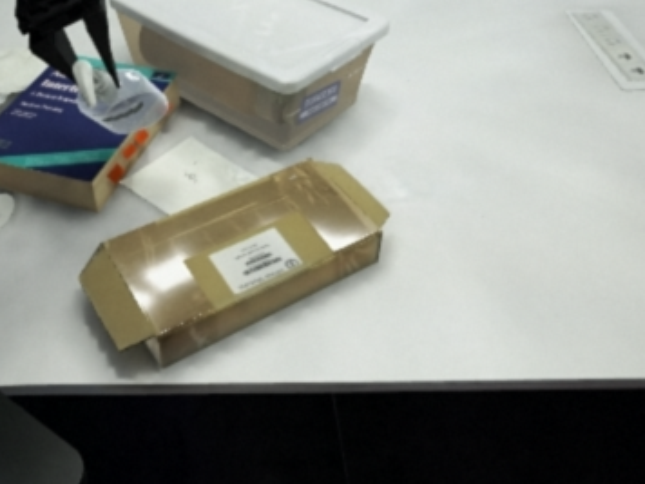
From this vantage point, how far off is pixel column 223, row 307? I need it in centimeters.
It's about 66.6 cm away.
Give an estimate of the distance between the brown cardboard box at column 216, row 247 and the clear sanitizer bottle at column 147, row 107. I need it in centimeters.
Roughly 16.3 cm.
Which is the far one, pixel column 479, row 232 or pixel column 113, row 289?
Pixel column 479, row 232 is more distant.
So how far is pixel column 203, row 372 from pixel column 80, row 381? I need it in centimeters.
About 11.4 cm apart.
